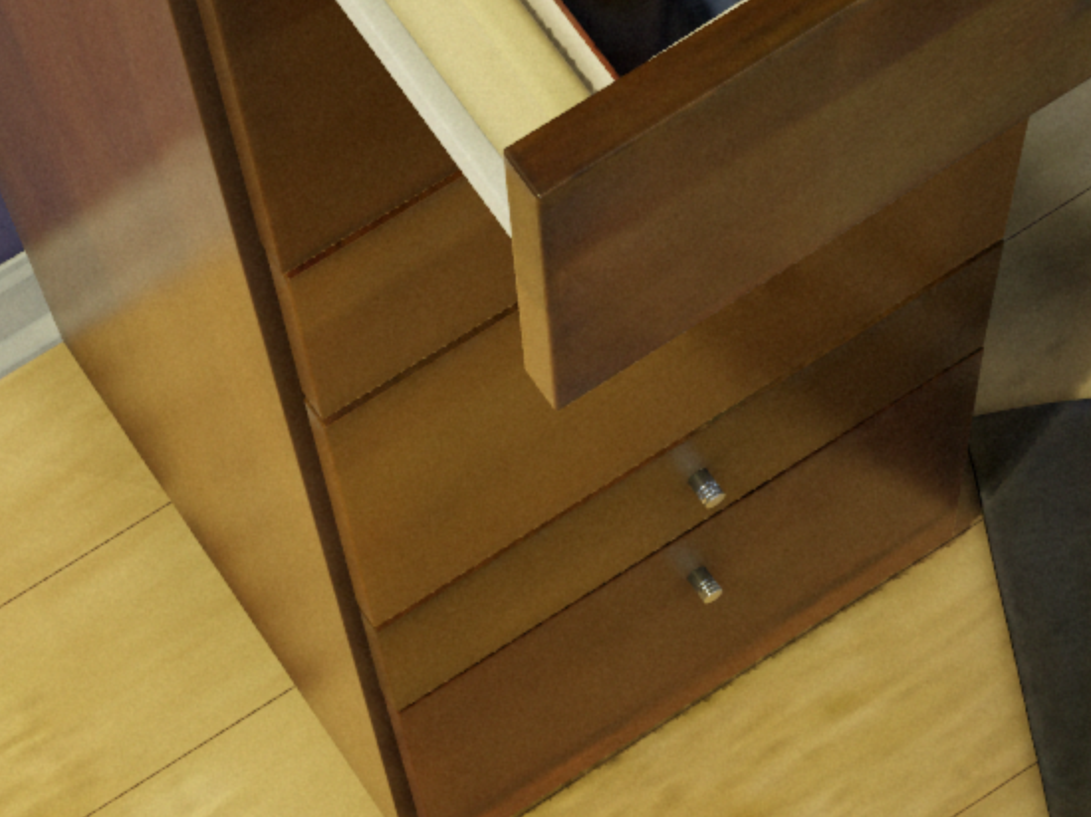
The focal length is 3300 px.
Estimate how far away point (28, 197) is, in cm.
167.0
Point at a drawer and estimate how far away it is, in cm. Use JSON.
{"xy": [758, 558], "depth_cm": 171.9}
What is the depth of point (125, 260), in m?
1.458
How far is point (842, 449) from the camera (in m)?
1.655
